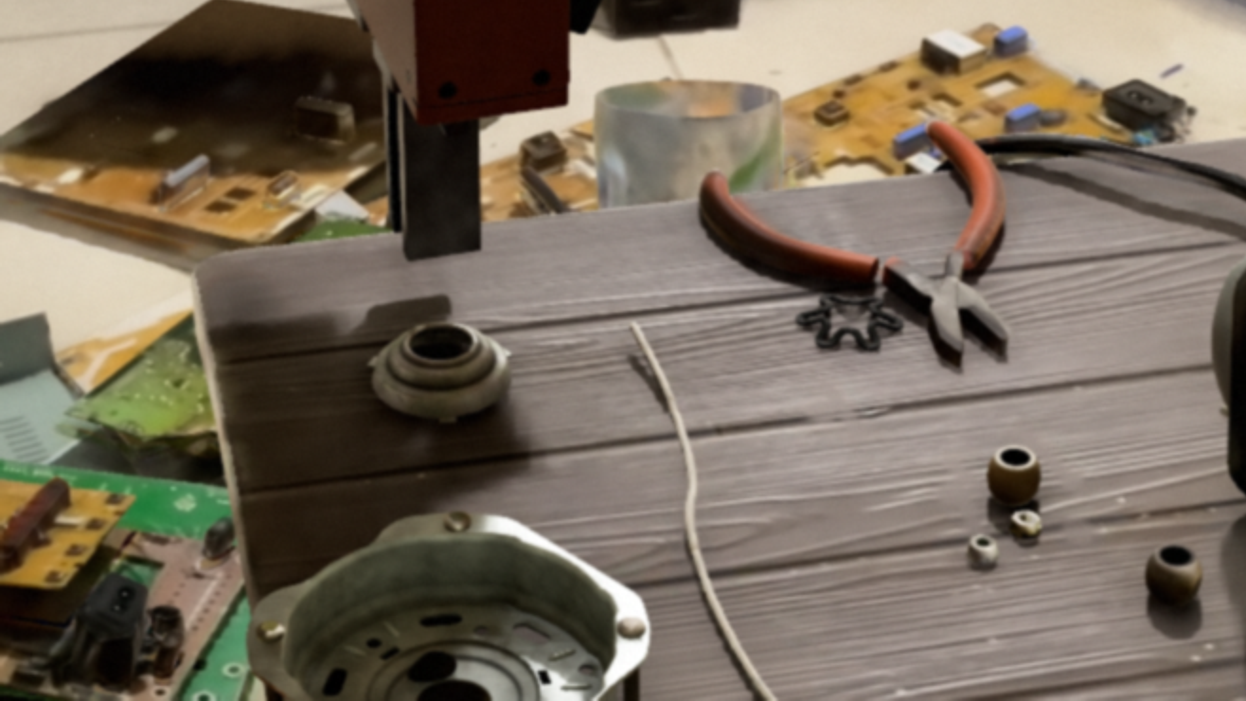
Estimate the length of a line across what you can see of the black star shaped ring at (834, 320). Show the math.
True size ~ 3.3 cm
Edges: (795, 319), (903, 324)
Apparent size = sqrt((903 - 795)**2 + (324 - 319)**2) = 108 px
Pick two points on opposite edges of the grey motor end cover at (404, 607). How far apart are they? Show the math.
True size ~ 9.9 cm
Edges: (256, 607), (643, 607)
Apparent size = 643 - 256 = 387 px
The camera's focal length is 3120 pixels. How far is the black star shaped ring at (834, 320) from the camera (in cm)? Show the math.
Distance from the camera = focal length * true size / apparent size = 3120 * 3.3 / 108 = 95.3 cm
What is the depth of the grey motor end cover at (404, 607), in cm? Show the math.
Distance from the camera = focal length * true size / apparent size = 3120 * 9.9 / 387 = 79.8 cm
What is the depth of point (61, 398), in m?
1.66
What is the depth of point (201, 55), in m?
1.94
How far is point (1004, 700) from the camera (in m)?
0.82
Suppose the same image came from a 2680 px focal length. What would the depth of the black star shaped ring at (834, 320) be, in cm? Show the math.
Distance from the camera = focal length * true size / apparent size = 2680 * 3.3 / 108 = 81.9 cm
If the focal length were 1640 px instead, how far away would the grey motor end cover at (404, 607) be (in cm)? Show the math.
Distance from the camera = focal length * true size / apparent size = 1640 * 9.9 / 387 = 42.0 cm
